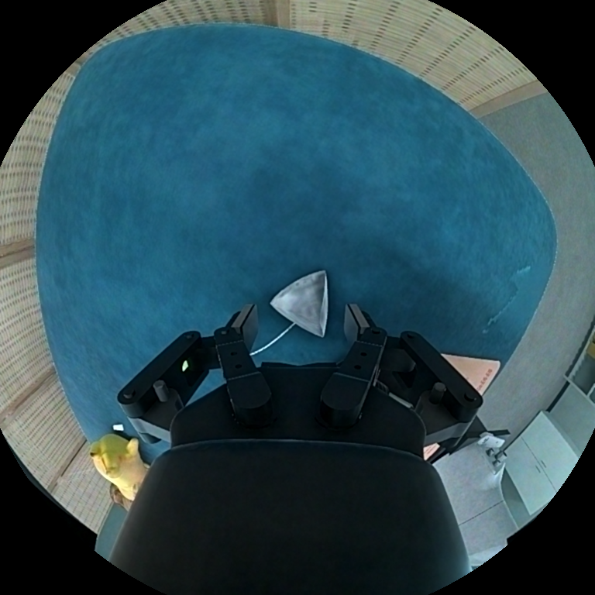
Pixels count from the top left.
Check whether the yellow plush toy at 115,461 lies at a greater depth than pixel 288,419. yep
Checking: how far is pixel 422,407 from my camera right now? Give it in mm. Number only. 68
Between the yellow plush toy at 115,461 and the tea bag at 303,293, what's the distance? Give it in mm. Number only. 432
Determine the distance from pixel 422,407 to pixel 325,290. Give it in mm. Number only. 107
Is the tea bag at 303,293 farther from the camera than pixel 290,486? yep
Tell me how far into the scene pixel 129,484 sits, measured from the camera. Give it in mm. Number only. 222
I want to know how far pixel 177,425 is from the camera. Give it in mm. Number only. 55
